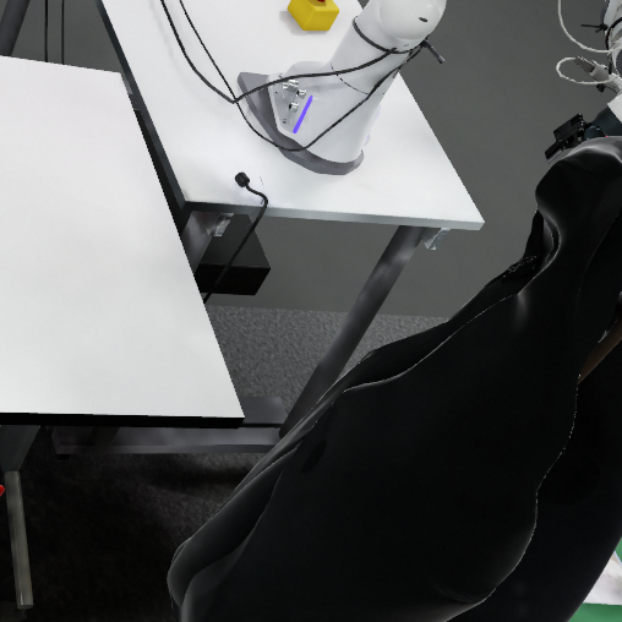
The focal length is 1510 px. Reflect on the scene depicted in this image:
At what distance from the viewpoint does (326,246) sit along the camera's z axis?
3748 millimetres

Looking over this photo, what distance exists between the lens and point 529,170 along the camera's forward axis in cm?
442.4

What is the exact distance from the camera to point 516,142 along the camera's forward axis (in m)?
4.501

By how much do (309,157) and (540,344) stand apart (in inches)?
38.21

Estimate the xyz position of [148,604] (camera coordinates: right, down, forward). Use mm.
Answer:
(-299, 540, 2772)

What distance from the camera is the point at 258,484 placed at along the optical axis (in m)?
2.014

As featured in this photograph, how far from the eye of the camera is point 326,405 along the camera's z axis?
1959mm

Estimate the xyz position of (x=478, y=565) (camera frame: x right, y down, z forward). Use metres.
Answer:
(0.204, 0.310, 1.853)

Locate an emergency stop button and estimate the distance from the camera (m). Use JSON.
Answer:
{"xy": [310, 10], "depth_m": 2.874}

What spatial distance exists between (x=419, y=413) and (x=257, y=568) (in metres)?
0.338

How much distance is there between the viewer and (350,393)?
6.261 feet

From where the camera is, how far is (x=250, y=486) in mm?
2038

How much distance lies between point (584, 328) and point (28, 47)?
242.2 cm

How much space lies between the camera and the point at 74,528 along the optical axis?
2.814 meters

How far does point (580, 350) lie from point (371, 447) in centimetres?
30.2
